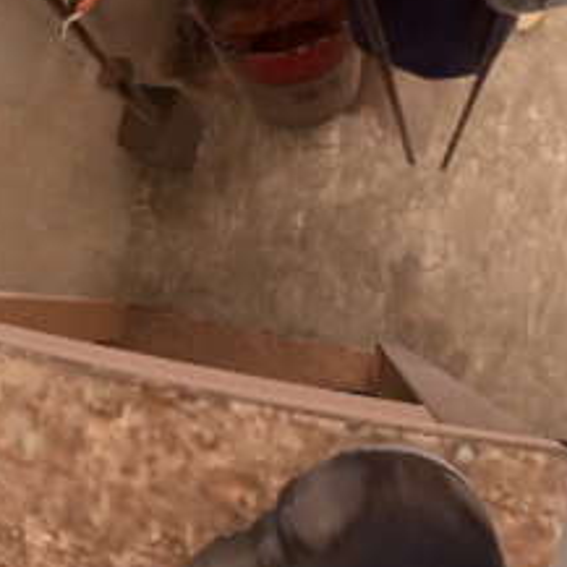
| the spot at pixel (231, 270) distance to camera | 86 cm |
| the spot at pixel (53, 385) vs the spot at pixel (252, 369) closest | the spot at pixel (53, 385) |
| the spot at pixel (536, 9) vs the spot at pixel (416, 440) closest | the spot at pixel (416, 440) |
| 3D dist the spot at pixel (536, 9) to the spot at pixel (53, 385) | 29 cm |
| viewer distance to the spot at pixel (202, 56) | 88 cm |
